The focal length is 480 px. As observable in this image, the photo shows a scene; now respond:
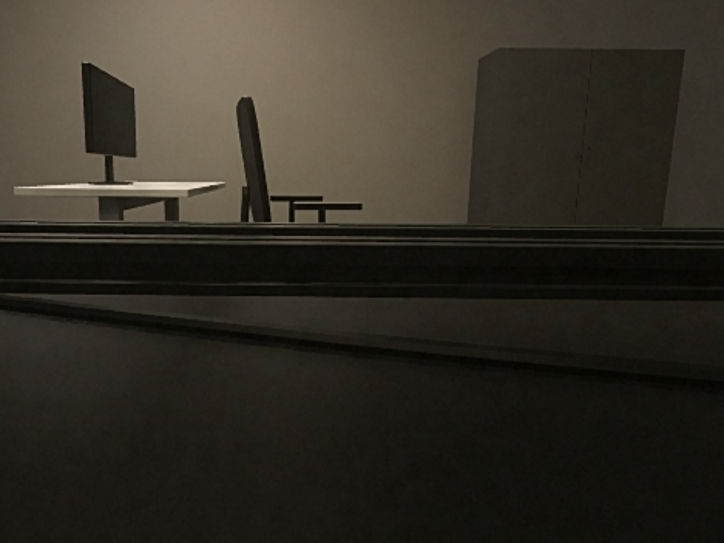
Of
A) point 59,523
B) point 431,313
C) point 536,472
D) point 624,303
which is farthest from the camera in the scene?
point 624,303

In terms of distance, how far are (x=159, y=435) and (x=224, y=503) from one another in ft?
0.089

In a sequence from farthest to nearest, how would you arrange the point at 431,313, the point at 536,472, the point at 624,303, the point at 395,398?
the point at 624,303 → the point at 431,313 → the point at 395,398 → the point at 536,472

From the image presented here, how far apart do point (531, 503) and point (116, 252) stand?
0.192 metres

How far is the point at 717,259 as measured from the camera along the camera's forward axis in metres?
0.262

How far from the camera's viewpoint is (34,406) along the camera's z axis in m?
0.107

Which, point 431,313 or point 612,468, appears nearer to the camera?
point 612,468

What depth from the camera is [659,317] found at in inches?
8.88

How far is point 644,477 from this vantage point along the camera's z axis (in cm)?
10.6

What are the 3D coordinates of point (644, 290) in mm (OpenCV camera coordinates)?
(129, 8, 259)

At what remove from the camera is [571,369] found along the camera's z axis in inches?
5.93

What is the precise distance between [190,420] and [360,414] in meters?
0.040

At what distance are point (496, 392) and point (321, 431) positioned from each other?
0.171 feet

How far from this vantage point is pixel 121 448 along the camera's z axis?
95 millimetres

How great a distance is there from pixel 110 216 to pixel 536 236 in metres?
1.639

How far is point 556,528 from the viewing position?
0.290 feet

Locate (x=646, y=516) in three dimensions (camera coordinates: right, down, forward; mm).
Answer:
(46, 41, 94)

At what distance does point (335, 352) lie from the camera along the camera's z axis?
6.22 inches

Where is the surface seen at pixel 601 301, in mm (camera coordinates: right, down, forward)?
(106, 13, 247)

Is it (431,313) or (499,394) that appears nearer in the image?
(499,394)

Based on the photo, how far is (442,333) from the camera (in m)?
0.184

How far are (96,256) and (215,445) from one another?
5.94 inches
